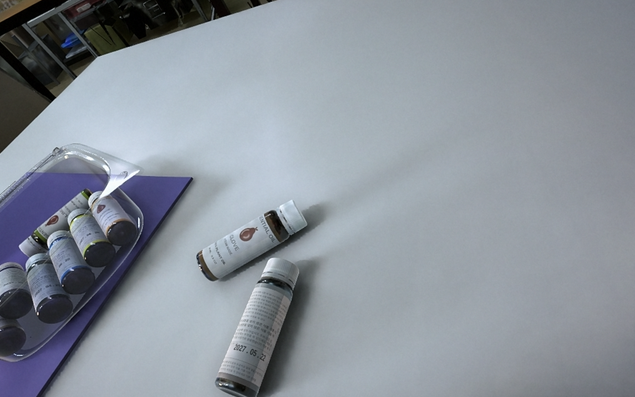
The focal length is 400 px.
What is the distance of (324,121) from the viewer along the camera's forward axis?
1.197 ft

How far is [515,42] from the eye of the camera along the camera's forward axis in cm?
33.5

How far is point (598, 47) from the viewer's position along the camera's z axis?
294 millimetres

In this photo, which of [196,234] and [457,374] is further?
[196,234]

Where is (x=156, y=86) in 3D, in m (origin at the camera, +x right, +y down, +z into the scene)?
(-0.235, -0.163, 0.583)

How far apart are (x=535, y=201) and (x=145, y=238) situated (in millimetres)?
299

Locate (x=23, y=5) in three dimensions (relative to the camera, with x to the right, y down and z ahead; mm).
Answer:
(-998, -655, 1355)

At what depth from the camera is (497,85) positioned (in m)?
0.309

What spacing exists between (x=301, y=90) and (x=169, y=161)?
6.22 inches

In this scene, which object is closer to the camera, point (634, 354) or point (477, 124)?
point (634, 354)

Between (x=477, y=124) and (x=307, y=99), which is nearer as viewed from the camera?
(x=477, y=124)

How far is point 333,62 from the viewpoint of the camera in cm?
42.9

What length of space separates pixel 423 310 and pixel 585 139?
5.83 inches

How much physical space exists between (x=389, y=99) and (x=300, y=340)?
218 mm

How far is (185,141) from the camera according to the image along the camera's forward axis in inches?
17.36

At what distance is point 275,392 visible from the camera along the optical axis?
0.217 m

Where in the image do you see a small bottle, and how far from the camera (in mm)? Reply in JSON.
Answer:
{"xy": [236, 382], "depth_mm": 205}

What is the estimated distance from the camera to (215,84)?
0.509 meters
